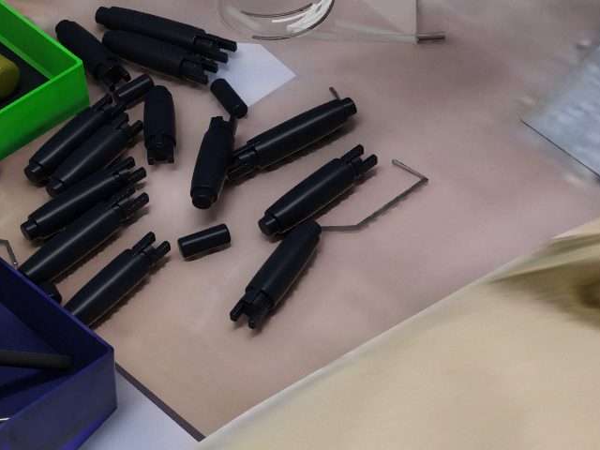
Query: quick q: pixel (98, 161) under 20 in from the cam?
Result: nope
Query: depth from camera for pixel (580, 77)
I need it in inches. Round it.
Result: Pixel (580, 77) sits about 43 in away.
Query: Estimate the true distance between pixel (534, 135) and pixel (98, 161). I need it in inches. Round it.
Result: Approximately 9 in.
Query: Judging from the image, how far is pixel (580, 77) from pixel (407, 225)? I need it in inches. Round it.
Result: Around 6 in.
Query: Tell me the distance from the viewpoint to pixel (534, 135). I need it in inches. Round it.
Result: The camera is 42 in from pixel (534, 135).
Query: Depth check: is pixel (28, 157) in front of pixel (489, 315) from the camera's point of view?
Result: nope
Query: closer to camera: pixel (407, 225) or pixel (424, 435)?
Result: Pixel (424, 435), it seems.
